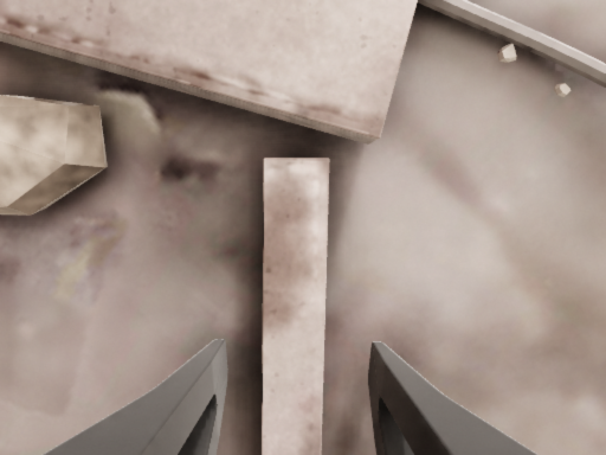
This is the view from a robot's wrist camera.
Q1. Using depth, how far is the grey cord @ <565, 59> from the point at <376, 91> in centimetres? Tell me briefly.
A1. Around 5.6 centimeters, point to point.

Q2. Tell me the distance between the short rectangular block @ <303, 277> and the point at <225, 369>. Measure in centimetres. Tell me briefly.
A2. About 3.6 centimeters, straight-line.

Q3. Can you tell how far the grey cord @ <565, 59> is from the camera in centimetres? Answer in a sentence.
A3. I'd estimate 10.4 centimeters.

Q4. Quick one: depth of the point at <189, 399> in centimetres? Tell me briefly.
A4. 7.8 centimeters.

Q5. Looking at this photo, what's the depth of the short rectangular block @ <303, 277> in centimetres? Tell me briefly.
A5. 10.0 centimeters, roughly.

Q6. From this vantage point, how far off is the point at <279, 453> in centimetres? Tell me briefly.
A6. 10.6 centimeters, roughly.

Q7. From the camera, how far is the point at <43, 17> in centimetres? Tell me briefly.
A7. About 8.8 centimeters from the camera.

